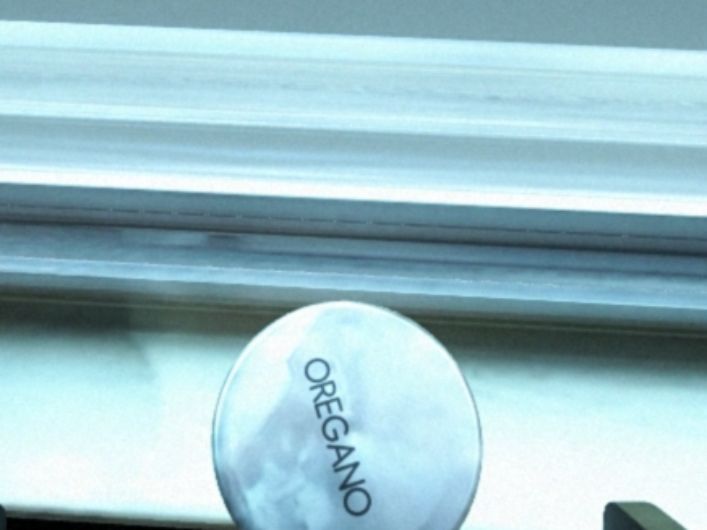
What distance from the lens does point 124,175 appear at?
0.155 metres

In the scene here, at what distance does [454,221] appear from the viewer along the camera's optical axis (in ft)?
0.560

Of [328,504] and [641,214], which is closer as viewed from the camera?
[328,504]

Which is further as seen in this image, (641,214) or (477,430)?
(641,214)

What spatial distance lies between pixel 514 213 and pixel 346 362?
0.076 meters

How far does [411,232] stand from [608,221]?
0.167 ft

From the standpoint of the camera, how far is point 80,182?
15.4 centimetres

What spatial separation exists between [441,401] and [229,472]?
0.036m

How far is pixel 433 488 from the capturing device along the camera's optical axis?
4.08 inches

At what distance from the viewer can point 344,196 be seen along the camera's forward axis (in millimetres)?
158

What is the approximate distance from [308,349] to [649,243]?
0.119 m

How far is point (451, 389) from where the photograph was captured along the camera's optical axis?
0.108m

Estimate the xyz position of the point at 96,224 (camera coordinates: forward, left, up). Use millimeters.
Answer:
(181, 76, 12)

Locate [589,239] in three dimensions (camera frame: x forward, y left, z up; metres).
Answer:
(0.181, -0.065, 0.008)

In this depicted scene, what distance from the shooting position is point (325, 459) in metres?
0.103

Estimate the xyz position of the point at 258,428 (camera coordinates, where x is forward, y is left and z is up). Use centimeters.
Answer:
(10.4, 1.6, -2.6)

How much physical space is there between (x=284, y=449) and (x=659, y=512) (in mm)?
53

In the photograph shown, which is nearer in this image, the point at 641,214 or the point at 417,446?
the point at 417,446

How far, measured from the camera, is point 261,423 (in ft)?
0.342

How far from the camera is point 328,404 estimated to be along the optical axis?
0.348ft

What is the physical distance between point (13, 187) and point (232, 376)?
92 millimetres
